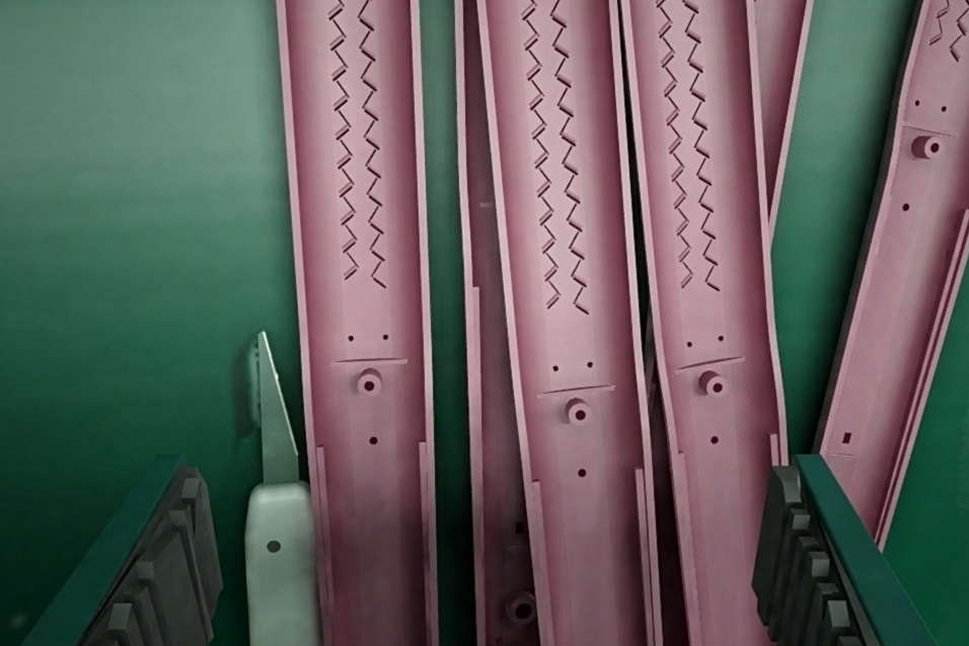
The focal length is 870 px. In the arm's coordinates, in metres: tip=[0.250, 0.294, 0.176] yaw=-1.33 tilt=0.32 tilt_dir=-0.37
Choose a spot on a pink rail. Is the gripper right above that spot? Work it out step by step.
Pink rail: pixel (572, 116)
Going straight down, the gripper lands at: (435, 370)
Error right in the picture ≈ 0.030 m
Error up in the picture ≈ 0.059 m
Picture right, in the arm's axes = (cos(yaw), sin(yaw)) = (cos(-1.33), sin(-1.33)) = (0.238, -0.971)
Picture up, in the arm's axes = (-sin(yaw), cos(yaw)) = (0.971, 0.238)
Move = error right × picture right + error up × picture up = 0.030 × (0.238, -0.971) + 0.059 × (0.971, 0.238) = (0.064, -0.015) m
Goal = tip + move = (0.250, 0.294) + (0.064, -0.015) = (0.314, 0.279) m
Distance to move = √(0.064² + (-0.015)²) = 0.066 m
Lined up (within 0.02 m)? 0.066 ≥ 0.02, so no
